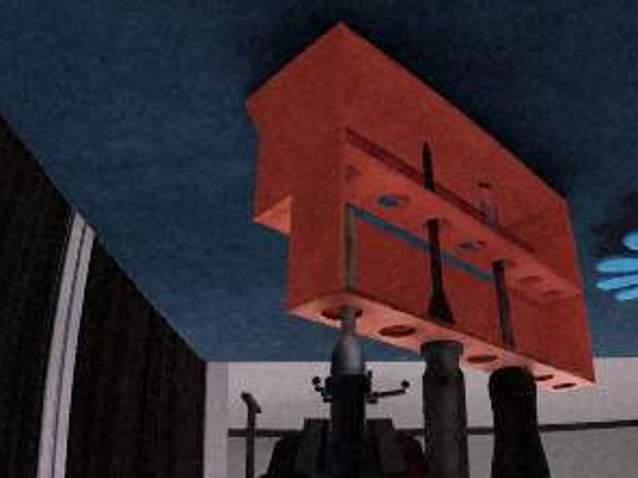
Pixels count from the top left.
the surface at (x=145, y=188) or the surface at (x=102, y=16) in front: surface at (x=102, y=16)
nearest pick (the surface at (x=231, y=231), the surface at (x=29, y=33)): surface at (x=29, y=33)
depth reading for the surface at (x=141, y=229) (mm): 345
